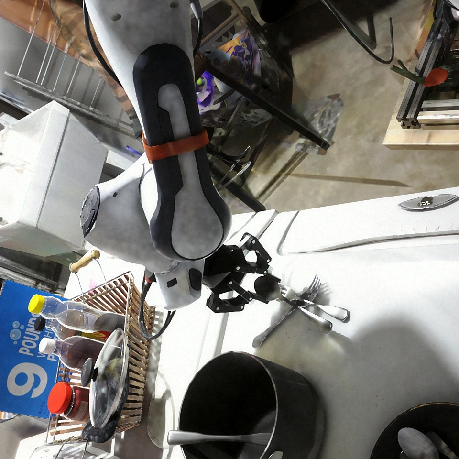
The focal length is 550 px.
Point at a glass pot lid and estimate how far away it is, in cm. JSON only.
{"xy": [110, 372], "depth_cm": 99.7}
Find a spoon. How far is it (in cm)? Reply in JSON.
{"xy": [272, 293], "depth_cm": 91.0}
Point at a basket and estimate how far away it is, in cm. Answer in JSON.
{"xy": [74, 268], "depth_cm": 124.8}
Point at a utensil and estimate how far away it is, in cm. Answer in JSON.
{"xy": [177, 435], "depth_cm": 82.8}
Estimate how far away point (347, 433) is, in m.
0.759
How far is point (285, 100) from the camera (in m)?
2.660
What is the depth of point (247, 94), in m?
2.093
